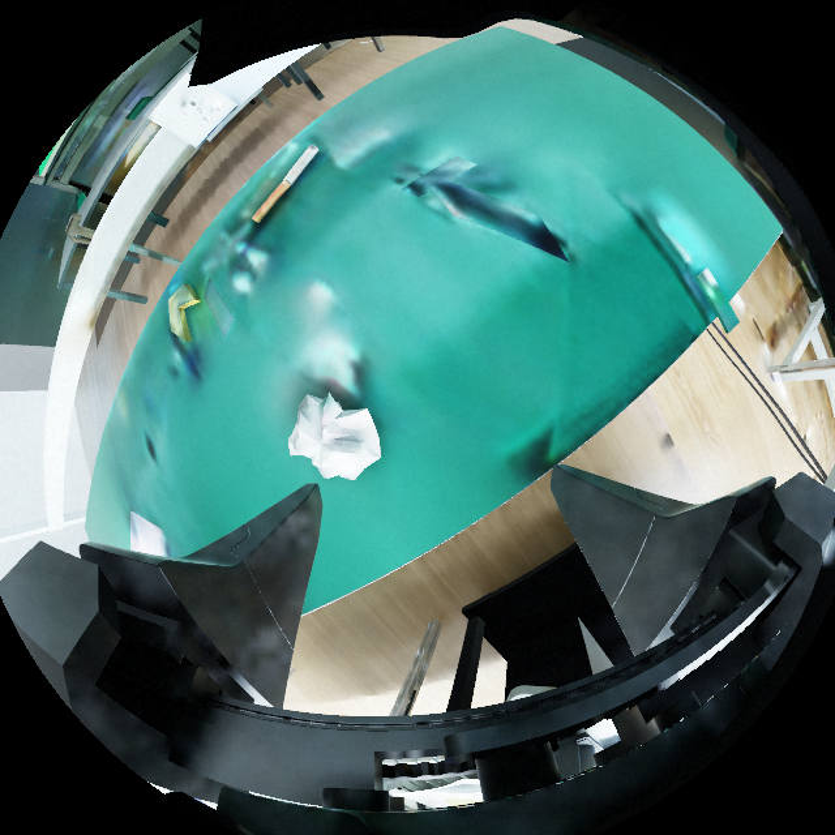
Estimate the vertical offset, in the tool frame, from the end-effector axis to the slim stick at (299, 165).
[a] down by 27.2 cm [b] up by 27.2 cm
[b]
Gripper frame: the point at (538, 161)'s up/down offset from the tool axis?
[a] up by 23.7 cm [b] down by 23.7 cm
[a]
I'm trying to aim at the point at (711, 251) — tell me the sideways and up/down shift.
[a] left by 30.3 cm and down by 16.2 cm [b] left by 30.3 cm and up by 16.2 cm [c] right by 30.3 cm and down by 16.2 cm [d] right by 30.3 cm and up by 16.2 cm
[d]
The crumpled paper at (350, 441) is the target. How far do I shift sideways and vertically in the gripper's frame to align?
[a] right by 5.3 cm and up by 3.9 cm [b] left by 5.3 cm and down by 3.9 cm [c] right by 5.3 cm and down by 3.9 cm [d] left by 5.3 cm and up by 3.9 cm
[b]
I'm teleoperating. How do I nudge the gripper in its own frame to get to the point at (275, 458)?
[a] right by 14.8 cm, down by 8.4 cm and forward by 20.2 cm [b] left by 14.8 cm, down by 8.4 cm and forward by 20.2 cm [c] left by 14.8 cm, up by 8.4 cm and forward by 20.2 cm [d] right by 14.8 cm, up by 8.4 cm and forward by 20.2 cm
[b]
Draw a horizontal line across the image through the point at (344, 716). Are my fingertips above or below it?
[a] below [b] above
[b]
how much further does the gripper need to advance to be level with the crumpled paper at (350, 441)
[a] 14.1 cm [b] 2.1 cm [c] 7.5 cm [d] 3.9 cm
[a]
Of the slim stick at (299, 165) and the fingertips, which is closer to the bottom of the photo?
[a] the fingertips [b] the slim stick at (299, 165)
[a]
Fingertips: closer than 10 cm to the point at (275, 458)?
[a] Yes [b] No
[b]
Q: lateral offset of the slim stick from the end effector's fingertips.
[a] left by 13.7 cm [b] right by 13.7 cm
[a]
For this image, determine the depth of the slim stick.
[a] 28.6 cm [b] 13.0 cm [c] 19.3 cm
[a]
